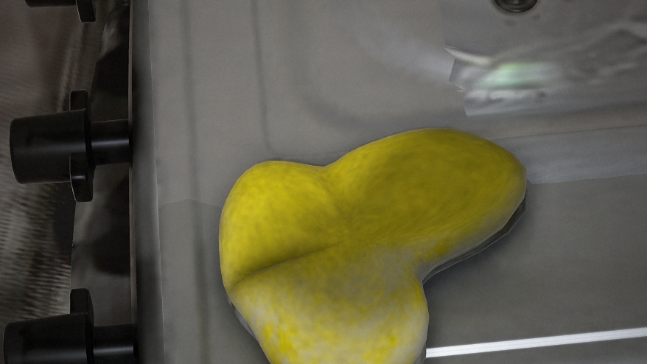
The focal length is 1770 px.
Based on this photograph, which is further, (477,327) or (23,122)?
(23,122)

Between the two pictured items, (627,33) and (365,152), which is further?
(627,33)

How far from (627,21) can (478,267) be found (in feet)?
0.376

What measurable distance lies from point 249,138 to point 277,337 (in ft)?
0.292

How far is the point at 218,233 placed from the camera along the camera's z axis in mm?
548

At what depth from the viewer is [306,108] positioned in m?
0.582

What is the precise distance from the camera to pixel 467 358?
0.518m

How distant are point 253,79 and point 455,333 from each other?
0.119m

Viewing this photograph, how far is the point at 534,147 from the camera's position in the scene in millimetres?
565

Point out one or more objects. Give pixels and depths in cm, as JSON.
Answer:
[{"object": "stove knob", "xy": [71, 151], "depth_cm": 61.1}, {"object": "yellow sponge", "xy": [330, 269], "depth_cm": 51.8}]

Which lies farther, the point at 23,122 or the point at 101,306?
the point at 101,306

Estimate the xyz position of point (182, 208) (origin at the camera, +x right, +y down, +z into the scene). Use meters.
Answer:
(-0.044, 0.008, 0.551)

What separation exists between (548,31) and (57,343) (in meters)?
0.194

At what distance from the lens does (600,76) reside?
0.592 metres

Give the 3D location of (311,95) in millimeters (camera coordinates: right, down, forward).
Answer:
(-4, -29, 589)

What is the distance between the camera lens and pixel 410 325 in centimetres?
50.7

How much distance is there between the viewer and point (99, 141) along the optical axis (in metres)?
0.616

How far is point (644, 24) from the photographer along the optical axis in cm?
60.1
